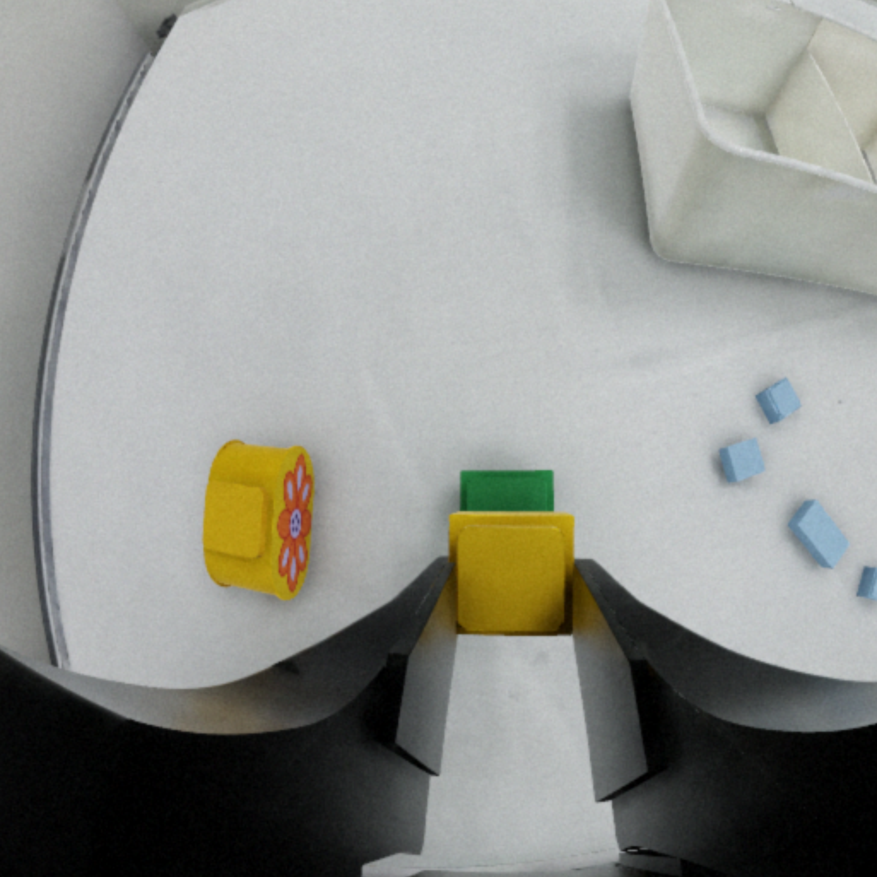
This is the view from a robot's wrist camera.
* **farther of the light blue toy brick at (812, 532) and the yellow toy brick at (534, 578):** the light blue toy brick
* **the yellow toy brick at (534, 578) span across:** 3 centimeters
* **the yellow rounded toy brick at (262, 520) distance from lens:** 15 centimeters
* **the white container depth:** 19 centimeters
